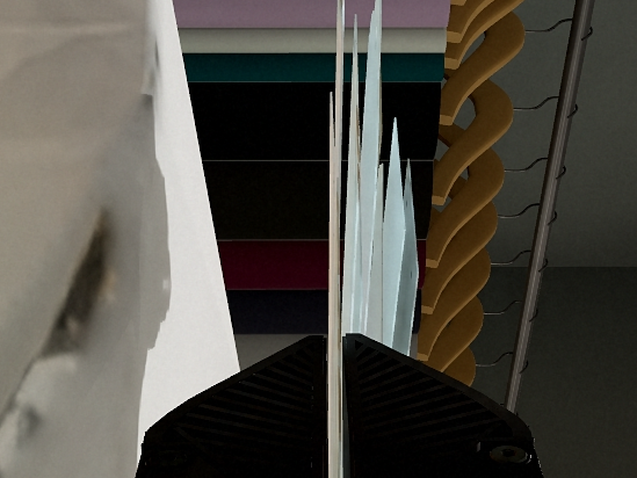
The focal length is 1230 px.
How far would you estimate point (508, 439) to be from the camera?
0.543 feet

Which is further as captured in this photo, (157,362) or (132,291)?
(157,362)

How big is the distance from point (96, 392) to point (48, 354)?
0.020 m

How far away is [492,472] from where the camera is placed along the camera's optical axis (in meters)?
0.156

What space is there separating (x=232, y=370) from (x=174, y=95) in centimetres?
18.7

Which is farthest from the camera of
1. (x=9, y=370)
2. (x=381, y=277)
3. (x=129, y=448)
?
(x=129, y=448)

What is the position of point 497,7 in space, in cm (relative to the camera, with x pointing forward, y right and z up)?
(142.1, 20.5, 26.6)

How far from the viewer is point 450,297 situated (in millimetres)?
1759

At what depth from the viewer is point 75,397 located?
349mm

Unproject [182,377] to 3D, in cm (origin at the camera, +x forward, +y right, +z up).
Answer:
(46.4, -5.1, -5.2)

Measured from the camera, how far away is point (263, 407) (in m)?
0.177

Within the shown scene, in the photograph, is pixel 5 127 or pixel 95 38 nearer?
pixel 5 127

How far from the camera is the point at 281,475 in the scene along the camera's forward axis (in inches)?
6.26

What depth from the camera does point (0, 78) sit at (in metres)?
0.401

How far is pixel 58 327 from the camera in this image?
0.349m

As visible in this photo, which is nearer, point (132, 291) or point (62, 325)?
point (62, 325)

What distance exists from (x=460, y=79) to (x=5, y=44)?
1075 millimetres

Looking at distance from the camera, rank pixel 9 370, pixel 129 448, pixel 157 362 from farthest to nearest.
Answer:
pixel 157 362
pixel 129 448
pixel 9 370

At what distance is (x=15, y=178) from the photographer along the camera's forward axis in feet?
1.206

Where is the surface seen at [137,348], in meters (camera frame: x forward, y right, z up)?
(0.379, -0.056, -0.034)

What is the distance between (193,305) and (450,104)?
0.958m

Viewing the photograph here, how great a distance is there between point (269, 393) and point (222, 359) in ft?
1.297

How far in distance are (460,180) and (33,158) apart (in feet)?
4.832
